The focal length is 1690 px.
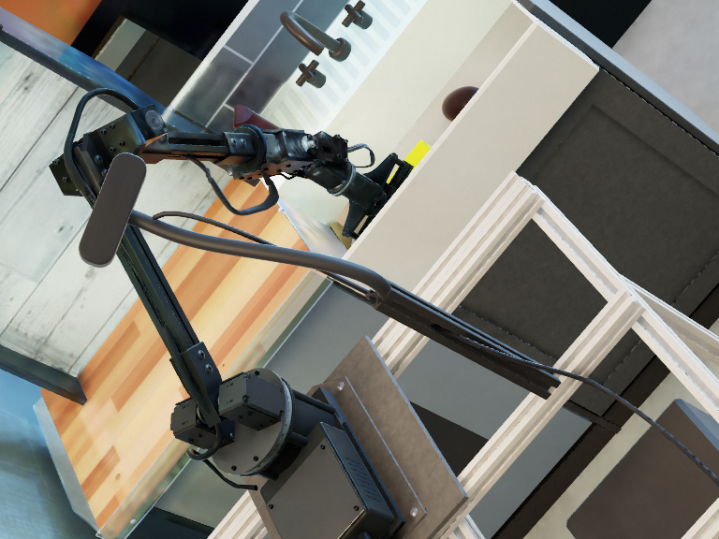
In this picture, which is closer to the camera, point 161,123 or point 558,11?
point 161,123

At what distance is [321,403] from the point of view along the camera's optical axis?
5.014 feet

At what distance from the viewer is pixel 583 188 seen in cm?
186.4

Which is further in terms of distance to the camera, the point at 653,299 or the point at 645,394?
the point at 645,394

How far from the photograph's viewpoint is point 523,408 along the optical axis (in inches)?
55.75

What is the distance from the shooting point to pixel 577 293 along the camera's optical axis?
1.950 m

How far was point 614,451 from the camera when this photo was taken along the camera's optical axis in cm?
211.0

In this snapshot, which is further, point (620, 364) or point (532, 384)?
point (620, 364)

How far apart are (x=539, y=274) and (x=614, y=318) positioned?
52.7 cm

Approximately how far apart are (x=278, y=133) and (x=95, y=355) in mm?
467

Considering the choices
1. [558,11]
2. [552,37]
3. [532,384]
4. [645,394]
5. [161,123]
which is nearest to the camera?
[532,384]

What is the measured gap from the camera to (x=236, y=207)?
6.320 feet

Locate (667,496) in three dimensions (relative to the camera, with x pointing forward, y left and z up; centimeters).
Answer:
(148.8, -27.0, -20.0)

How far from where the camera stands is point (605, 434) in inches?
83.09

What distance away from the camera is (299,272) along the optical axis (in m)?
1.800

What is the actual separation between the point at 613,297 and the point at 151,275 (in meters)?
0.399

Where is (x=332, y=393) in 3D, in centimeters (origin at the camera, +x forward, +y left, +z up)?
(157.5, 2.5, -11.5)

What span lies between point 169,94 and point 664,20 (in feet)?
3.740

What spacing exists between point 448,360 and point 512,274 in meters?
0.125

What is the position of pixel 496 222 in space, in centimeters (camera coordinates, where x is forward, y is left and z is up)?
(153.1, -12.4, 4.3)

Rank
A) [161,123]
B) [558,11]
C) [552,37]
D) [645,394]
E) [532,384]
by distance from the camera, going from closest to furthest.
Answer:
[532,384] < [161,123] < [552,37] < [558,11] < [645,394]

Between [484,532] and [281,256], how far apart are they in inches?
37.35

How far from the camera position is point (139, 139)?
57.39 inches
